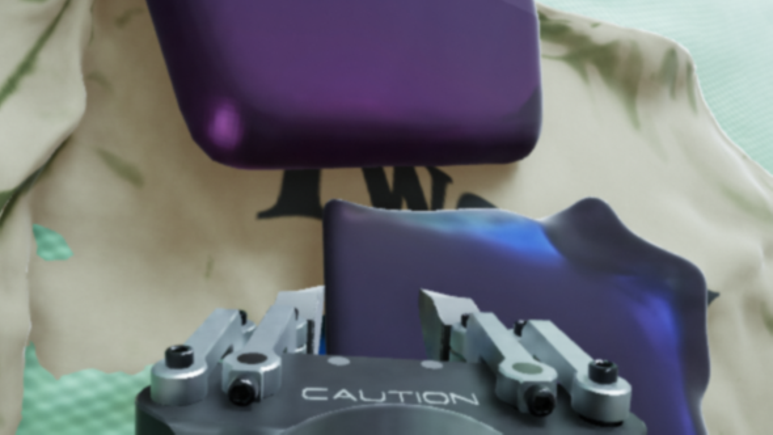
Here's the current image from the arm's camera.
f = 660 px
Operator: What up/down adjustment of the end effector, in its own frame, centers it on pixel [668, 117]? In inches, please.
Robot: Up by 2.4 in
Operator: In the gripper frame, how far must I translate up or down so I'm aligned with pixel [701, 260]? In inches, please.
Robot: Down by 1.2 in
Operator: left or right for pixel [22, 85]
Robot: Left
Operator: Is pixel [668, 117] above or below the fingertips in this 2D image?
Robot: Above
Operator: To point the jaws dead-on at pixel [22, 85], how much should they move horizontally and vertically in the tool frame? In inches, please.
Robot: Left by 5.0 in / up by 3.0 in
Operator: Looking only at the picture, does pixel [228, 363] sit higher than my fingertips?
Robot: No
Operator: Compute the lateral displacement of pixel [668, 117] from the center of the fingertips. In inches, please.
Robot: Right by 8.8 in
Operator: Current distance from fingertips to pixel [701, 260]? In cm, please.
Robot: 29.2 cm
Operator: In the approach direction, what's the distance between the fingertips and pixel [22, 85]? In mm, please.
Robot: 13 mm
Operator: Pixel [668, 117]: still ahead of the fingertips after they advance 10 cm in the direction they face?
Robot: Yes
